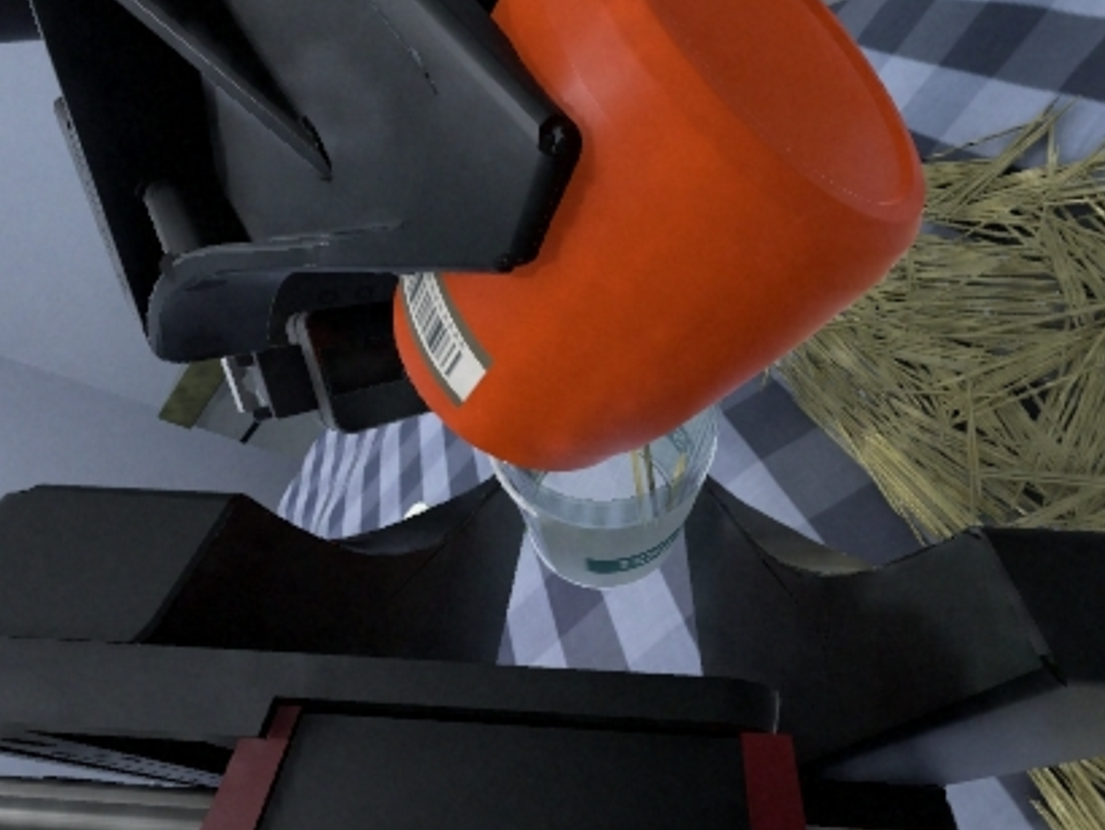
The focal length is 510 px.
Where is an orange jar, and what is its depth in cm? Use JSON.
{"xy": [761, 114], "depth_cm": 3.7}
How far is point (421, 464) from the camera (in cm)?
52.1
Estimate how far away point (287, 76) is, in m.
0.057
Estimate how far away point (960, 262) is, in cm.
25.7
